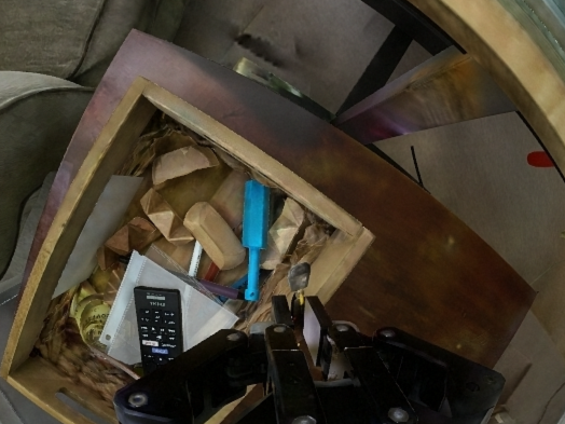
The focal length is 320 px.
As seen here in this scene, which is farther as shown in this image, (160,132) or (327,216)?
(160,132)

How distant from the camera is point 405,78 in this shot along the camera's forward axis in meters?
0.372

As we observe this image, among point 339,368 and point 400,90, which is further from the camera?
point 400,90

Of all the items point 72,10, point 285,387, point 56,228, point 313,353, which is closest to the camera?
point 285,387

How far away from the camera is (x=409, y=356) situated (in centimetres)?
10.9

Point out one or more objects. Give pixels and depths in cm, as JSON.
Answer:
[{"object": "wooden block", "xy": [228, 244], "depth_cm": 29.1}, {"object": "clear plastic sleeve", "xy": [198, 323], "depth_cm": 28.1}, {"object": "grey rectangular card", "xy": [100, 220], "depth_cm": 25.0}]

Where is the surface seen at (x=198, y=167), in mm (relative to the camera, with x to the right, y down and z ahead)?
(-75, -41, 285)

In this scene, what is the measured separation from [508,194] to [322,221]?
3.531ft

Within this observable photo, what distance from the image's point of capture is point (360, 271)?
350 millimetres

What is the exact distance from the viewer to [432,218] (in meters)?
0.356

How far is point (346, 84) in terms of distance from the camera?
2.930ft

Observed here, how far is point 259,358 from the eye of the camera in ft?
0.373

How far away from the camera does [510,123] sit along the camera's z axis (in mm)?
973

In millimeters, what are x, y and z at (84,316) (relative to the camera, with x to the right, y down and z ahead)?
(-202, 105, 275)

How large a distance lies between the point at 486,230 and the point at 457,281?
80.8 centimetres

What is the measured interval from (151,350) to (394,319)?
27.9 cm

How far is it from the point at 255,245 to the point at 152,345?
143 millimetres

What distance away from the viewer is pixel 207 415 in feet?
0.317
